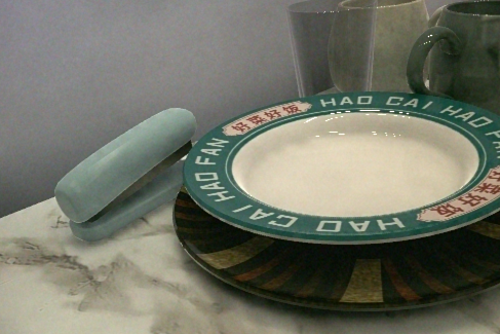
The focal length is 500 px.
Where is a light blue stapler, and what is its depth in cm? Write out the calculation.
Location: (137, 179)
Opposite edges: (64, 214), (190, 141)
Span in the image = √((190 - 64)² + (214 - 141)²) = 146 px
Physical span ≈ 9.7 cm
Distance = focal length · physical span / span in the image = 500 · 9.7 / 146 = 33.2 cm
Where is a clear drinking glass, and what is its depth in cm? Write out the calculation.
Location: (336, 47)
Opposite edges: (291, 49), (374, 42)
Span in the image = √((374 - 291)² + (49 - 42)²) = 83 px
Physical span ≈ 6.7 cm
Distance = focal length · physical span / span in the image = 500 · 6.7 / 83 = 40.4 cm
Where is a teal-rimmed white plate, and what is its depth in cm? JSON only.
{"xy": [438, 155], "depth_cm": 32.8}
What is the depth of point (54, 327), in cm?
23.9
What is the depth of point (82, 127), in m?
0.412
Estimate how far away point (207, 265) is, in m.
0.243
